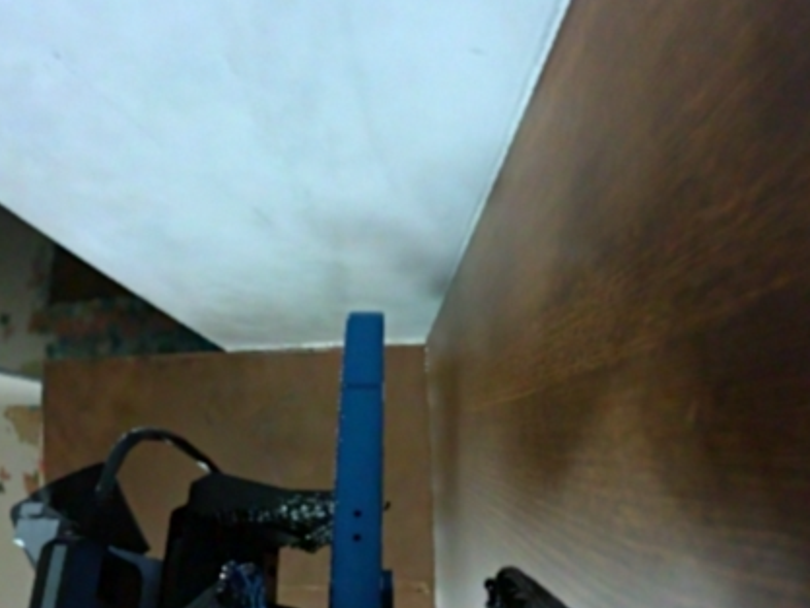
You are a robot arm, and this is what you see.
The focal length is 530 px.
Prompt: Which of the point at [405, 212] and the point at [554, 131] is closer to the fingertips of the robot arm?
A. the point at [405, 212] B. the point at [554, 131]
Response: B

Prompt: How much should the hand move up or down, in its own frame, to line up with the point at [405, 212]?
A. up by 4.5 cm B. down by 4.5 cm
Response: A

